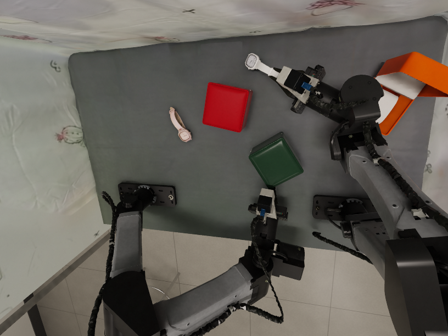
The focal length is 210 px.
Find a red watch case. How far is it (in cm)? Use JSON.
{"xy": [229, 100], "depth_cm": 49.4}
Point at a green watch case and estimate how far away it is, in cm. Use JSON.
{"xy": [277, 154], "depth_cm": 50.5}
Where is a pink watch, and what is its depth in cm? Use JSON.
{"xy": [175, 120], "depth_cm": 59.3}
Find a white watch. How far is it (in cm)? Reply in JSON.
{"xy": [253, 62], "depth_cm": 48.7}
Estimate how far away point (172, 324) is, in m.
0.319
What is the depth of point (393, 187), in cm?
26.5
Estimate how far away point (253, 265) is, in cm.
43.6
